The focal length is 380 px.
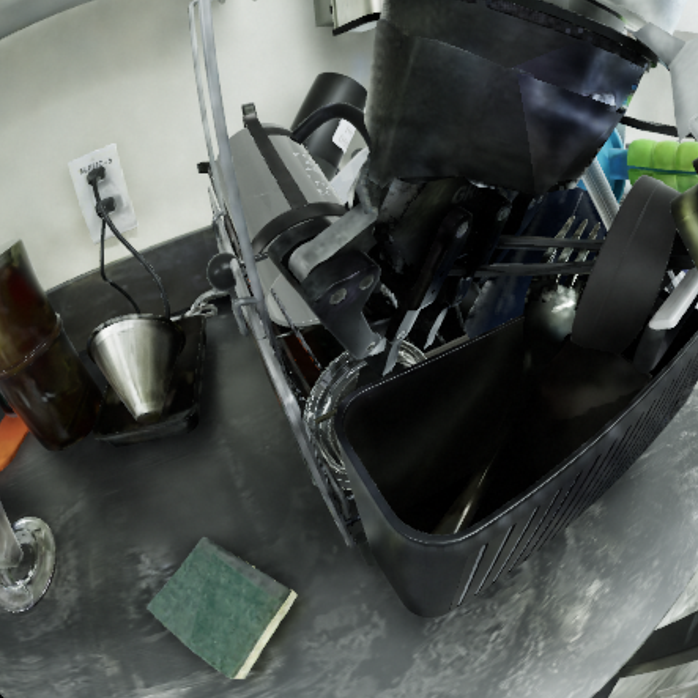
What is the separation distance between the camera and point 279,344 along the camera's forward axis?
0.345m

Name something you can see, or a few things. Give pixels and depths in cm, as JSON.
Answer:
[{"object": "dark round lid", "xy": [651, 230], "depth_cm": 8.9}, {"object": "dark brown tall container", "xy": [63, 402], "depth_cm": 31.1}]

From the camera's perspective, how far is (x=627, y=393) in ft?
0.368

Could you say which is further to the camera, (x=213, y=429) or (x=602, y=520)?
(x=213, y=429)

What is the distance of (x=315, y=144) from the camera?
1.235 ft

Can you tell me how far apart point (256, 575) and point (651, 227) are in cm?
26.7

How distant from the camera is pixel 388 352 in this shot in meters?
0.178

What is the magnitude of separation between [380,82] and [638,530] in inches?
11.65

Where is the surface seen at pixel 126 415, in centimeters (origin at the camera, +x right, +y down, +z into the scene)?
(-23.8, 7.5, 35.7)

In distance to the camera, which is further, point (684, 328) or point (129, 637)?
point (129, 637)

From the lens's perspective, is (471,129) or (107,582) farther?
(107,582)

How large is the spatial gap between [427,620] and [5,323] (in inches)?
15.68

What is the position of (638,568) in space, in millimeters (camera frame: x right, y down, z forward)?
(181, 152, 168)

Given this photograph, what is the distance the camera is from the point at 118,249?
17.72 inches

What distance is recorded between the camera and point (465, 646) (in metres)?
0.167

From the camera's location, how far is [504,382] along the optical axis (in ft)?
0.523

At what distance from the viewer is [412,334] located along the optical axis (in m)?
0.213

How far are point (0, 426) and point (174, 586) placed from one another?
38.8 centimetres
